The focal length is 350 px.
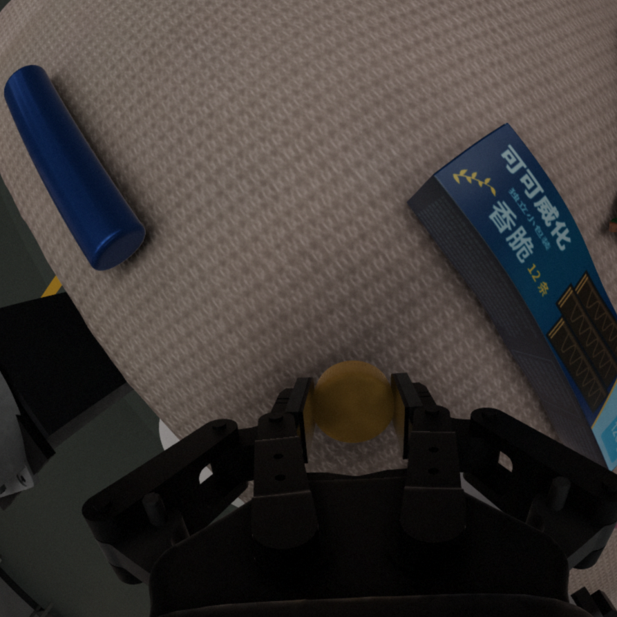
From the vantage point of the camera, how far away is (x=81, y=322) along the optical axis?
0.37 m

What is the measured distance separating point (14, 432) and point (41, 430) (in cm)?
2.9

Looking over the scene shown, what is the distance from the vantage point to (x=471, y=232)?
0.14 metres

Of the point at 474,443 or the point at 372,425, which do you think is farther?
the point at 372,425

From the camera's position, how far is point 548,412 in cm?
17.9

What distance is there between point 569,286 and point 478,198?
0.06 m

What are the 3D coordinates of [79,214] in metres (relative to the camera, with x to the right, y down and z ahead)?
(-0.124, -0.052, 0.158)

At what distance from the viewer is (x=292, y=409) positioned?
120mm

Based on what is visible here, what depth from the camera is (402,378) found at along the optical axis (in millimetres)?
140

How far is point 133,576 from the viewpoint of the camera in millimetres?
64

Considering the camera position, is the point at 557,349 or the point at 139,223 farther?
the point at 139,223

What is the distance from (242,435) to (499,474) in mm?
87

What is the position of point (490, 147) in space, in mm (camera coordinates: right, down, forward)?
(78, -71, 127)

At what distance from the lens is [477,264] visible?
0.495 feet

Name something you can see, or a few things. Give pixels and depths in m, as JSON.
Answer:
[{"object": "blue cookie box", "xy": [520, 284], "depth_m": 0.132}]

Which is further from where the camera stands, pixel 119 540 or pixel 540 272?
pixel 540 272

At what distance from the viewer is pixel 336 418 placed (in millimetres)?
143

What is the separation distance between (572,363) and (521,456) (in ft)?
0.30
